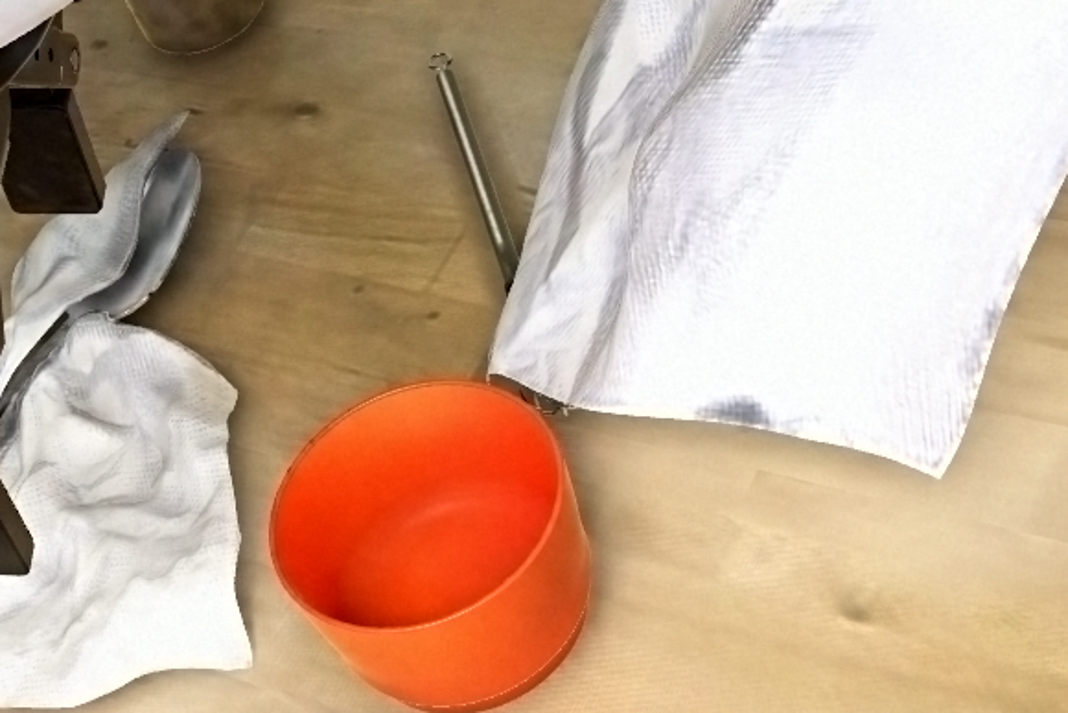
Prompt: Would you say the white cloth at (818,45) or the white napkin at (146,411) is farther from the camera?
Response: The white napkin.

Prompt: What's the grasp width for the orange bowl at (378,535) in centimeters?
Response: 7.2 cm.

